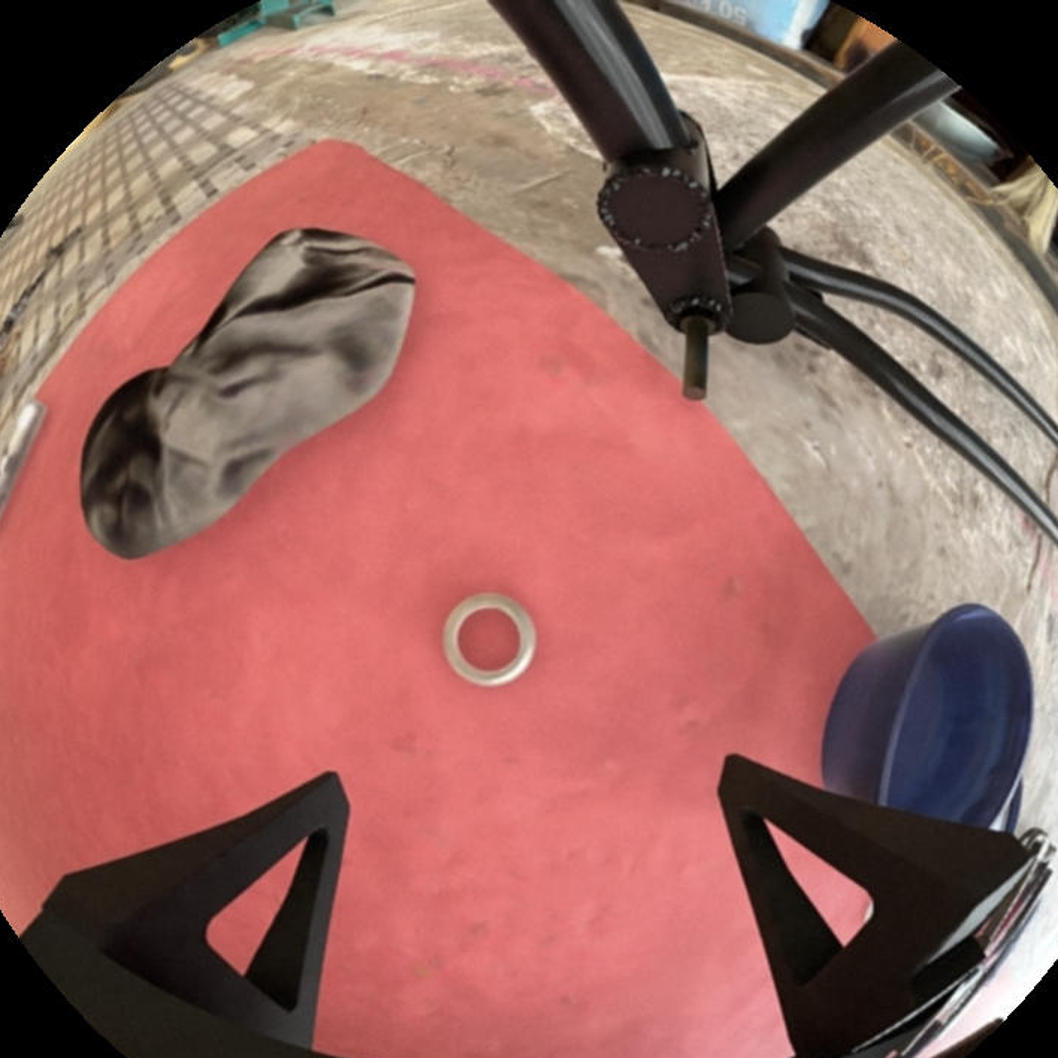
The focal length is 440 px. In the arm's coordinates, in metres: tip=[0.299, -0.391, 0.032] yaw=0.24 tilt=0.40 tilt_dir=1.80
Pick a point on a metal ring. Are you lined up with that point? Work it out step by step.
Metal ring: pixel (455, 652)
Where the gripper would land: (530, 725)
Error right in the picture ≈ -0.028 m
Error up in the picture ≈ 0.034 m
Picture right, in the arm's axes = (cos(yaw), sin(yaw)) = (cos(0.24), sin(0.24)) = (0.971, 0.238)
Picture up, in the arm's axes = (-sin(yaw), cos(yaw)) = (-0.238, 0.971)
Move = error right × picture right + error up × picture up = -0.028 × (0.971, 0.238) + 0.034 × (-0.238, 0.971) = (-0.035, 0.026) m
Goal = tip + move = (0.299, -0.391) + (-0.035, 0.026) = (0.264, -0.365) m
Length of the move = √((-0.035)² + 0.026²) = 0.044 m
Lined up (within 0.02 m)? 0.044 ≥ 0.02, so no
